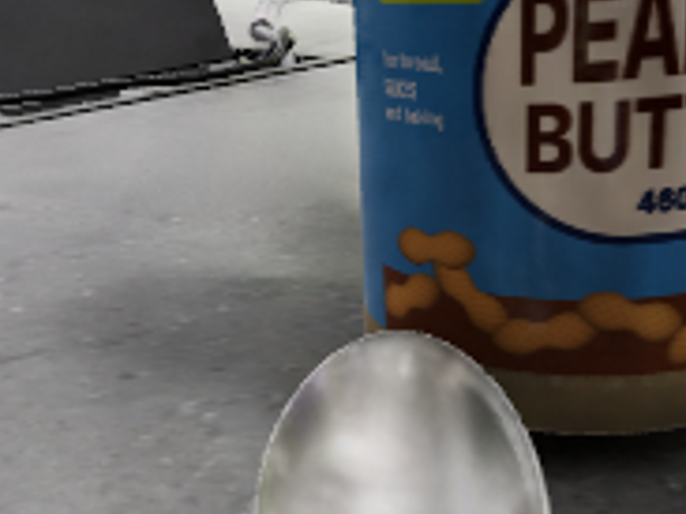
Input: What's the range from the camera to the point at (564,125)? (in centimetres)
Output: 16.6
Input: Depth estimate for the silver spoon located at (455,485), please. (in centimetres)
Output: 15.1
Input: If I drew a straight line from the silver spoon located at (455,485) to the blue jar located at (642,219), how long would it be? (in centimetres)
Output: 5.1
Input: What distance is the point at (170,422) from the camera at? (in centimetres)
Output: 20.0
Input: please estimate depth for the blue jar located at (642,219)
(in centimetres)
Output: 17.0
